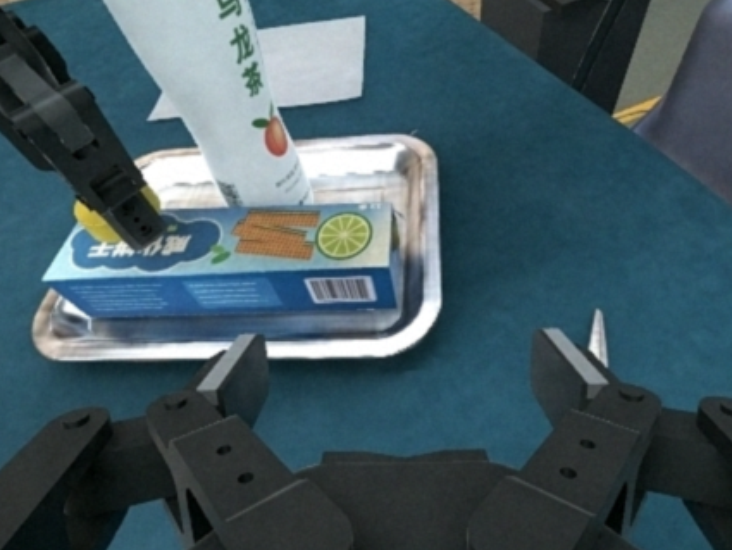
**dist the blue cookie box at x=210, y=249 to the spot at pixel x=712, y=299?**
12 inches

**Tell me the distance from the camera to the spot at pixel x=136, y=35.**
8 inches

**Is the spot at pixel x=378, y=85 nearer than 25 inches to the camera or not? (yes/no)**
Yes

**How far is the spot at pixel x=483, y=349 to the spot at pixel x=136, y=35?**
9 inches

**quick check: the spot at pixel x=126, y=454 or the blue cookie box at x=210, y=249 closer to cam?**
The spot at pixel x=126, y=454

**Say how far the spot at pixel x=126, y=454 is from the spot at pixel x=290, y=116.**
15 inches

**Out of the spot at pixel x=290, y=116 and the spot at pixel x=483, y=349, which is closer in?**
The spot at pixel x=483, y=349

